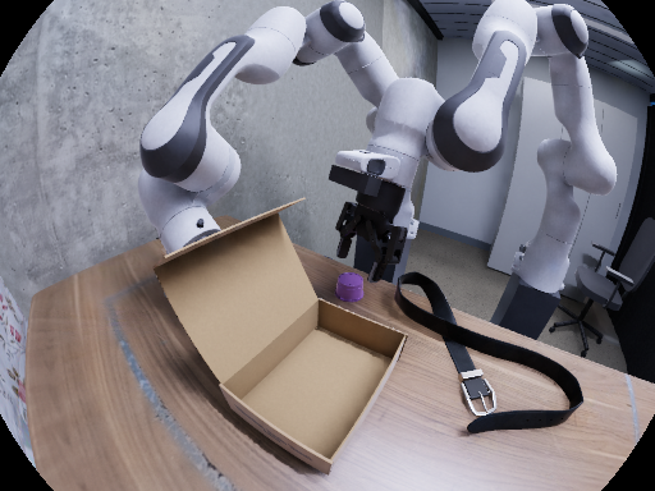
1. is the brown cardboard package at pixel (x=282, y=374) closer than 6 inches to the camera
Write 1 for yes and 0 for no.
0
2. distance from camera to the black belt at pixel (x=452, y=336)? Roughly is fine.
14 inches
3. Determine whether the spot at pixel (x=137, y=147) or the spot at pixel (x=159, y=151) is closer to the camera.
The spot at pixel (x=159, y=151)
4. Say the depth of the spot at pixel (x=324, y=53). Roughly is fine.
17 inches
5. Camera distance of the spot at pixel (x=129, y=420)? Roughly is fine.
8 inches
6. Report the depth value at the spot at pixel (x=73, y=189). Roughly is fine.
16 inches
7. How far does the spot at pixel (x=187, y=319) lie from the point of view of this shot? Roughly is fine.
9 inches
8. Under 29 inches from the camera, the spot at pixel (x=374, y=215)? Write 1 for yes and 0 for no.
1
